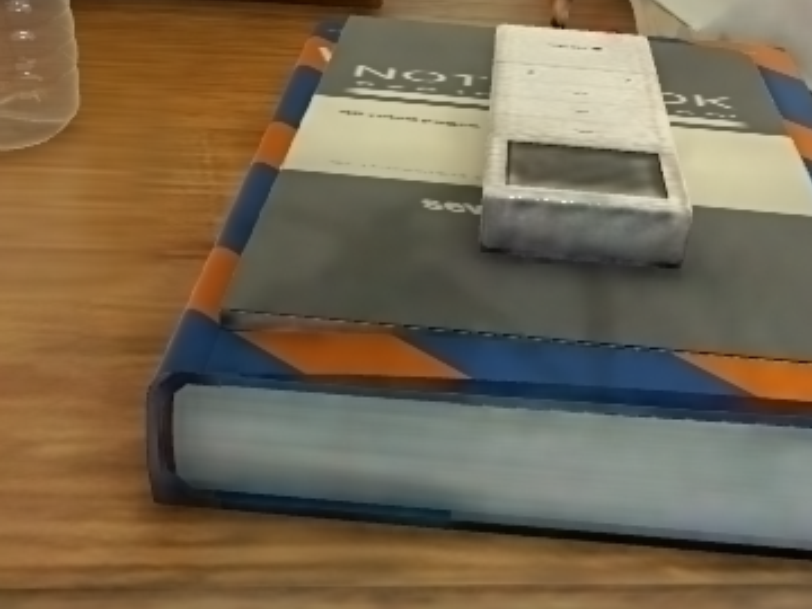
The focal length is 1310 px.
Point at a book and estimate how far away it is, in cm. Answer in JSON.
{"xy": [675, 425], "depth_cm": 24.5}
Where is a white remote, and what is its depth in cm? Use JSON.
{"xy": [558, 113], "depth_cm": 31.9}
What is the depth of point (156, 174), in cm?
39.7
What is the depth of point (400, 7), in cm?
57.7
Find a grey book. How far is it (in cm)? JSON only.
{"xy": [310, 258], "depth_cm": 27.4}
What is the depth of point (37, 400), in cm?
28.5
